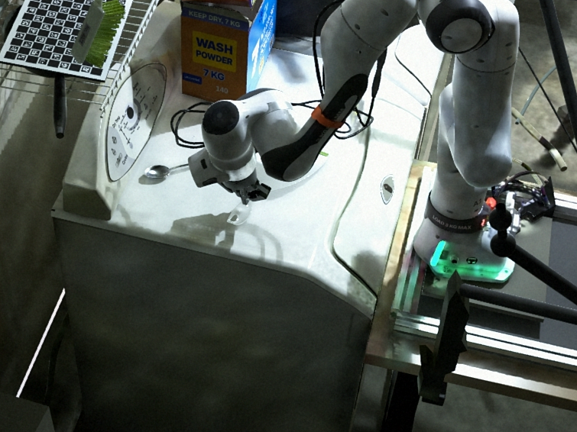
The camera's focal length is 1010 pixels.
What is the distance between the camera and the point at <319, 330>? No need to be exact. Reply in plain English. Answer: The camera is 2.2 meters from the point at <319, 330>.
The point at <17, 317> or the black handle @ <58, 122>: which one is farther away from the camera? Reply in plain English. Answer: My answer is the point at <17, 317>.
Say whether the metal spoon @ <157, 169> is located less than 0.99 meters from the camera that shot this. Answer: Nope
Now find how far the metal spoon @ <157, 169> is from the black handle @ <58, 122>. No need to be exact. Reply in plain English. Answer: About 0.5 meters, straight-line.
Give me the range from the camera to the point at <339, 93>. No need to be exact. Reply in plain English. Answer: It's about 1.7 meters away.
